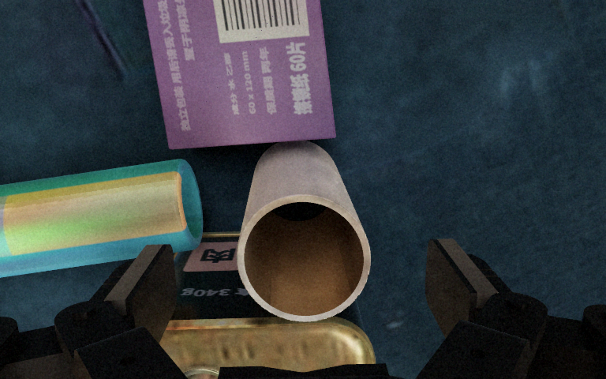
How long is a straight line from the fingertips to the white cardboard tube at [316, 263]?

5.3 centimetres.

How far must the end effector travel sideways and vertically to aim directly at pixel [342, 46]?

Right: 2.2 centimetres, up: 6.8 centimetres.

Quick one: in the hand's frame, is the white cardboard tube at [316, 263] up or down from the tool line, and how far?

Down: 2.2 centimetres.

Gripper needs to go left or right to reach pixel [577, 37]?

Right.

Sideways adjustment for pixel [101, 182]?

Left: 8.9 centimetres.

